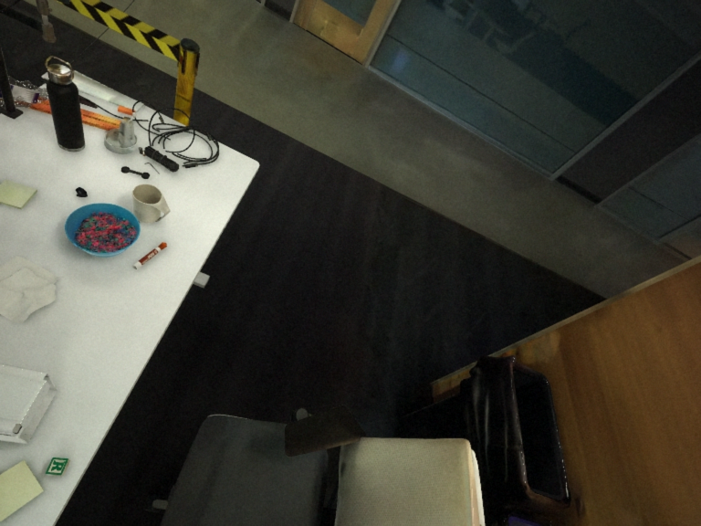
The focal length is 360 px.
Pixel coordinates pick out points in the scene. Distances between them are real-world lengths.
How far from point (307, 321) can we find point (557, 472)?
1.35 meters

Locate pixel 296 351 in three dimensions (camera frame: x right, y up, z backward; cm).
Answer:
(-29.9, -48.6, -198.0)

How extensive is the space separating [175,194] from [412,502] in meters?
1.19

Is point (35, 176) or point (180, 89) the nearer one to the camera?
point (35, 176)

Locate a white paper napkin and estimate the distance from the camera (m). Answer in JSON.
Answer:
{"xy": [36, 289], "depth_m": 0.911}

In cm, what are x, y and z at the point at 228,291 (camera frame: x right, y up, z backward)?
(-67.5, -15.9, -199.0)

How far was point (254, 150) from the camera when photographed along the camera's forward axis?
2686 millimetres

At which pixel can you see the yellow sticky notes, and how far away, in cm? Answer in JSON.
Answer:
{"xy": [13, 493], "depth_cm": 70.6}

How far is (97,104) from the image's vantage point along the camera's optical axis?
1311 mm

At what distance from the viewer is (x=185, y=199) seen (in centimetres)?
126.2

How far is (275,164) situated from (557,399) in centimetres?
228.0

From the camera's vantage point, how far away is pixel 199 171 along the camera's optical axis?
135.6cm

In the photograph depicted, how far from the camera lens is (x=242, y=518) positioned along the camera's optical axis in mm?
1034

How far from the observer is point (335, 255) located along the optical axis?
97.84 inches

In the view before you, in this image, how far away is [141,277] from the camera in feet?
3.45

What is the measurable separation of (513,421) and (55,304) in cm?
146.8

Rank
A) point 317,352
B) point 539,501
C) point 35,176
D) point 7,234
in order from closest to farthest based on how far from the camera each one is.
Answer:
point 7,234
point 35,176
point 539,501
point 317,352

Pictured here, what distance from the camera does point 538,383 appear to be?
4.867 feet

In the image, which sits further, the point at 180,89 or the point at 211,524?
the point at 180,89
